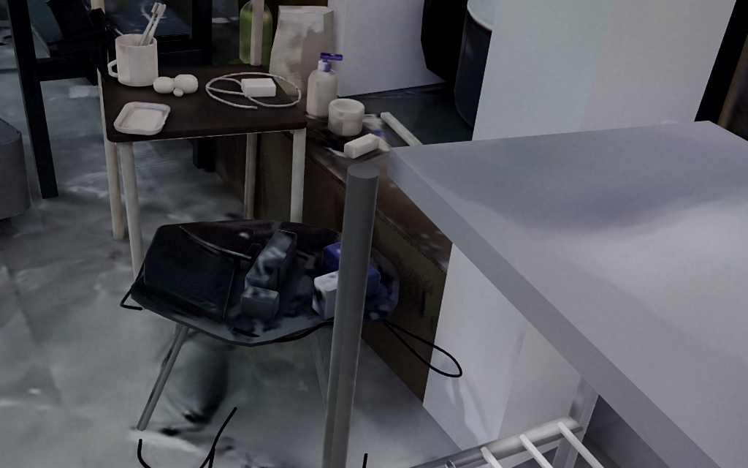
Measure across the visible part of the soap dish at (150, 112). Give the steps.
Physical span ~ 9.1 cm
Opposite edges: (117, 116), (165, 120)
Span in pixels = sqrt((165 - 117)**2 + (120 - 116)**2) = 48 px
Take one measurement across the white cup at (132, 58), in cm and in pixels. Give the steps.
Physical span ~ 12.1 cm
Opposite edges: (132, 33), (132, 87)
Span in pixels = 87 - 33 = 54 px
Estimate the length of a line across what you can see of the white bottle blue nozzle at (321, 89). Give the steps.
Physical span ~ 11.3 cm
Opposite edges: (320, 118), (323, 71)
Span in pixels = sqrt((323 - 320)**2 + (118 - 71)**2) = 47 px
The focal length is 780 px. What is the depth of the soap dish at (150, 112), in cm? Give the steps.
Distance from the camera = focal length * physical span / span in pixels = 780 * 9.1 / 48 = 147.9 cm
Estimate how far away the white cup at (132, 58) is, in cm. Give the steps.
Distance from the camera = focal length * physical span / span in pixels = 780 * 12.1 / 54 = 174.8 cm
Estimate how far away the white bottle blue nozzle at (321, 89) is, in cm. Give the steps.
Distance from the camera = focal length * physical span / span in pixels = 780 * 11.3 / 47 = 187.5 cm
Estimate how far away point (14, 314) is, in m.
1.65
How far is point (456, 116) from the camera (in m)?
2.00
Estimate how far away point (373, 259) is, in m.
1.54
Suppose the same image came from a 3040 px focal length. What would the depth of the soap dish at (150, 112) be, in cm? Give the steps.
Distance from the camera = focal length * physical span / span in pixels = 3040 * 9.1 / 48 = 576.3 cm
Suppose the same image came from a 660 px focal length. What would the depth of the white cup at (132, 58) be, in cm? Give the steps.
Distance from the camera = focal length * physical span / span in pixels = 660 * 12.1 / 54 = 147.9 cm
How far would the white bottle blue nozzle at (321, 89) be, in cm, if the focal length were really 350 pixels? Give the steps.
Distance from the camera = focal length * physical span / span in pixels = 350 * 11.3 / 47 = 84.1 cm
